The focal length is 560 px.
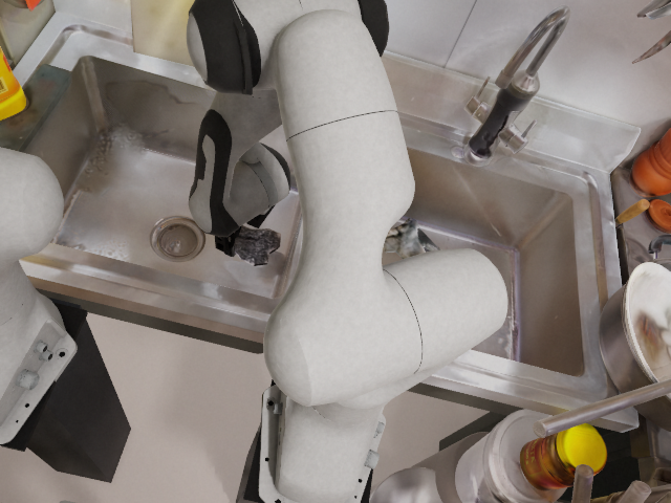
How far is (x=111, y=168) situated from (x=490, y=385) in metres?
0.912

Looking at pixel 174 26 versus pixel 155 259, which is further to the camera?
pixel 155 259

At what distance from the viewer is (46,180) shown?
51.6cm

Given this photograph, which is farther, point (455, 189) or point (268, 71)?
point (455, 189)

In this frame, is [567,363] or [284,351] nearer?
[284,351]

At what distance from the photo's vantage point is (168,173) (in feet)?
4.159

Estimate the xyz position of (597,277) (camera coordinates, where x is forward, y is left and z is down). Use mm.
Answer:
(1079, -504, 50)

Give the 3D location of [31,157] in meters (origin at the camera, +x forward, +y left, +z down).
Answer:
(0.517, 0.280, -0.087)

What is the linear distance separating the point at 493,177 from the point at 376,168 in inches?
29.32

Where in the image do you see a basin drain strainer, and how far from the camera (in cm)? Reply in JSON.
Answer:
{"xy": [181, 246], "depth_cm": 123.2}

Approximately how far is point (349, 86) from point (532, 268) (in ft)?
2.990

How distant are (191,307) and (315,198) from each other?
17.10 inches

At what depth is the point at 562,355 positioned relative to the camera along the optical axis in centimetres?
104.6

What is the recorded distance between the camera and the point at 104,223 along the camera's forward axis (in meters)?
1.175

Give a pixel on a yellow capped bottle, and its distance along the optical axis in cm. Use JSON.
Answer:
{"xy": [542, 463], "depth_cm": 96.7}

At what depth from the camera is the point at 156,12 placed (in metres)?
1.044

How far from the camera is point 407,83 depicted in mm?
1119

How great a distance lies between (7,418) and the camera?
72.9 cm

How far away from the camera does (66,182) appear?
1152 millimetres
